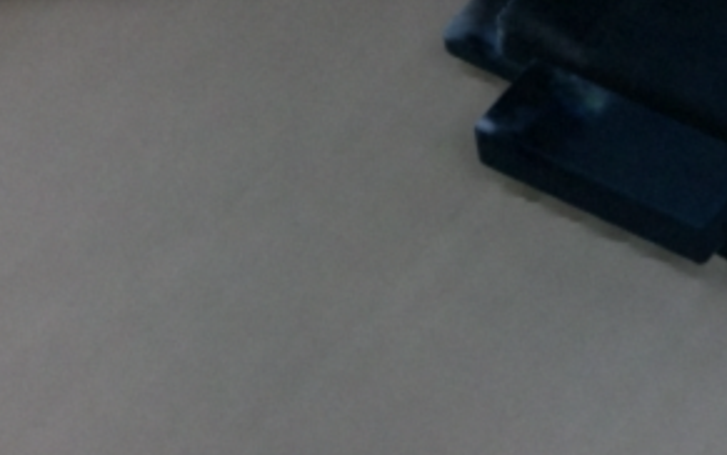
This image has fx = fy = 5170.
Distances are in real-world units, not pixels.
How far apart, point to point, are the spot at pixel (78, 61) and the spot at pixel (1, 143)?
approx. 1.3 centimeters
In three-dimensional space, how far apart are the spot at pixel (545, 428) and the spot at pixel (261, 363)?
approx. 2.9 centimeters
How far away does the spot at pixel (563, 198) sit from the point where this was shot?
approx. 49.3 centimeters
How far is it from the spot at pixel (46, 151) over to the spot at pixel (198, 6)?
approx. 2.3 centimeters
